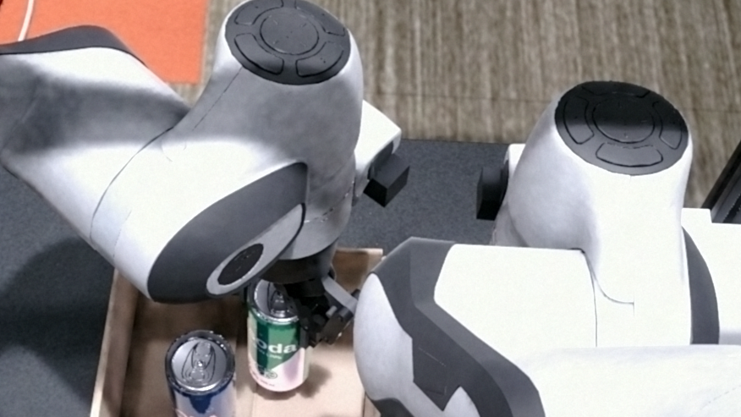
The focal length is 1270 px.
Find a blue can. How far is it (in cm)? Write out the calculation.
Position in the image: (197, 395)
Opposite edges: (168, 392), (235, 388)
Apparent size = sqrt((235 - 168)^2 + (392 - 388)^2) = 67 px
Real size: about 5.1 cm
Distance from the camera = focal length * real size / apparent size = 1270 * 5.1 / 67 = 96.7 cm
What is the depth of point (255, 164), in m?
0.677
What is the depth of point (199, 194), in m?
0.664
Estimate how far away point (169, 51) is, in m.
2.123
